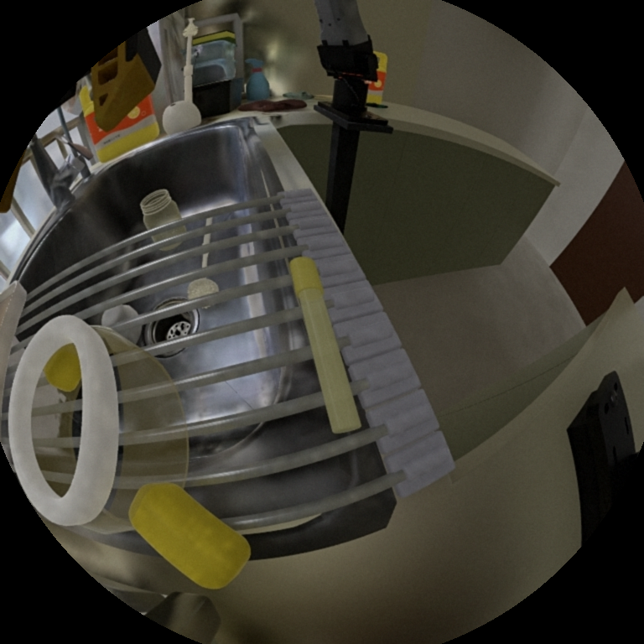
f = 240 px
**What's the as-the-crow-flies distance from the point at (x=309, y=406) to the white rounded utensil at (x=176, y=118), in cm? Answer in JSON.**
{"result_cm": 57.5}

**What is the depth value of the point at (x=215, y=487), in cm? Answer in JSON.**
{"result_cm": 7.2}

**What's the distance between the white-rimmed container at (x=61, y=361) and the pale yellow tube at (x=349, y=420), in cm? Answer in JSON.**
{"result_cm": 13.1}

**How far from the camera would you say the white rounded utensil at (x=176, y=118) is, in cm? Answer in JSON.**
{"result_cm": 29.0}

**How far off is the point at (x=75, y=306) from whoever took this picture, in cm? Answer in JSON.**
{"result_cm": 23.9}

**Estimate the true distance between the point at (x=196, y=218) and the point at (x=75, y=306). Report lengths in cm. Answer in JSON.**
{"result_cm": 34.1}

**When you look at this photo, can you tell me which of the two, the point at (x=131, y=305) or the pale yellow tube at (x=349, y=420), is positioned farther away from the camera that took it? Answer in JSON.**
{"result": "point at (x=131, y=305)"}

**For this photo, is the point at (x=196, y=218) or the point at (x=309, y=406) closer to the camera? Answer in JSON.**
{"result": "point at (x=309, y=406)"}

